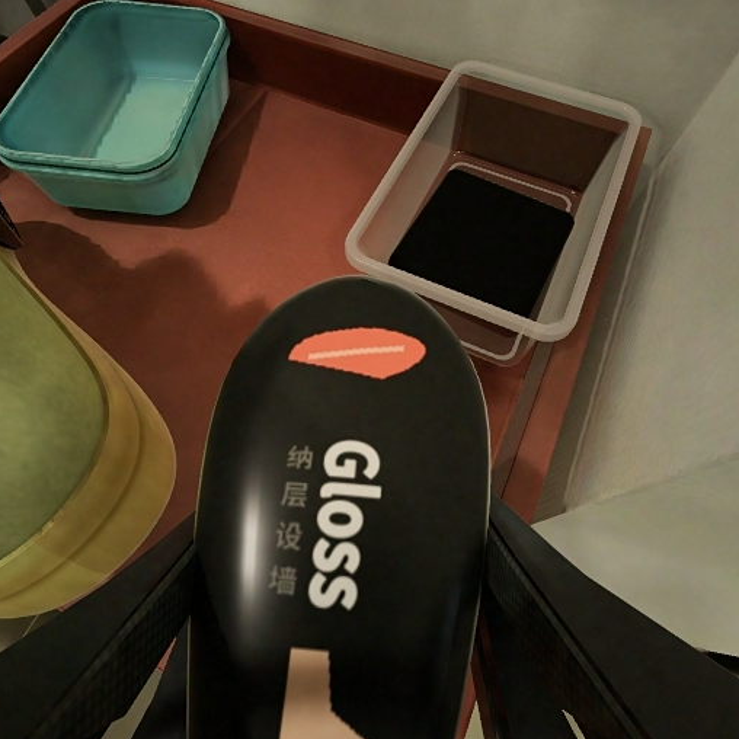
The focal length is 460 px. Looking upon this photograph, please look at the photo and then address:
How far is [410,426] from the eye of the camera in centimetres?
7.7

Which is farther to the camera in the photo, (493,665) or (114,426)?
(114,426)

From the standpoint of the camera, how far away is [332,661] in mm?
62

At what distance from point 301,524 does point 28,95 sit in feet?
1.262

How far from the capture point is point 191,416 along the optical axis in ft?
0.870

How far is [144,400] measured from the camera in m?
0.169

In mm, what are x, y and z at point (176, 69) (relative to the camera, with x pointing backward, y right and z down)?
(-383, -160, -251)

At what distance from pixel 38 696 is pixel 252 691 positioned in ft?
0.087

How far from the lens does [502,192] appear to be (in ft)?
0.986

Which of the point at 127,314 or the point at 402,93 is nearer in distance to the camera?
the point at 127,314

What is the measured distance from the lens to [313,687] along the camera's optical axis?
2.41 inches

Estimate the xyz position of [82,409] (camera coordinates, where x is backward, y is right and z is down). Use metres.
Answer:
(-0.130, -0.082, 0.011)

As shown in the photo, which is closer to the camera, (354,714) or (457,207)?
(354,714)

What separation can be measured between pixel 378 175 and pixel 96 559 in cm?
30.5

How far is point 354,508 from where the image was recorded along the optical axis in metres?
0.071

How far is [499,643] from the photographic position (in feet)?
0.265

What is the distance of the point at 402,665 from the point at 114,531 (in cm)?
11.5
